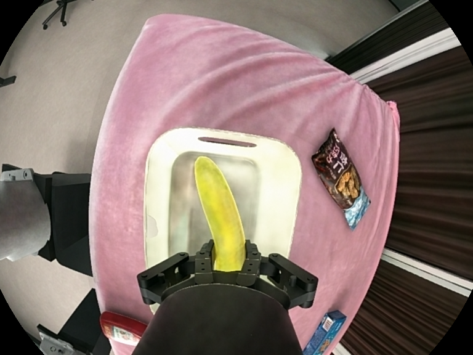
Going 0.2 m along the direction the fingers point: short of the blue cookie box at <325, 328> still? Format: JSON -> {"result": false}
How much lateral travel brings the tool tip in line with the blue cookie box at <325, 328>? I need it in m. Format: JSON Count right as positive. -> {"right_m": 0.248}
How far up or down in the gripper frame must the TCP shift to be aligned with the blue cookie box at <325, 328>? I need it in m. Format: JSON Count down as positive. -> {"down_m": 0.330}
